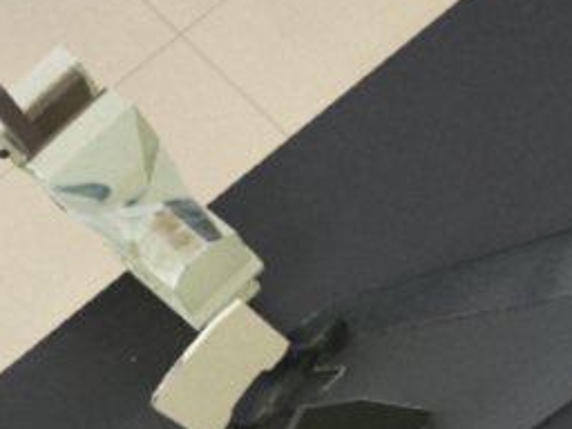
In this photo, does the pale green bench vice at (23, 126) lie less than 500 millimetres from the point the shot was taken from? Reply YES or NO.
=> NO
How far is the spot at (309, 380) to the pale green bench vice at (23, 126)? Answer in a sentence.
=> That's roughly 191 millimetres.
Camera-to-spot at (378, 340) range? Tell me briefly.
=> Roughly 1030 millimetres from the viewpoint.
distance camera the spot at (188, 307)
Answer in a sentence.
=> Its depth is about 1025 millimetres.
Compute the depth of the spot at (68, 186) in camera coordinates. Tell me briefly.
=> Approximately 1017 millimetres.
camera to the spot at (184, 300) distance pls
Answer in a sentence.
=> I'd say 1021 millimetres.
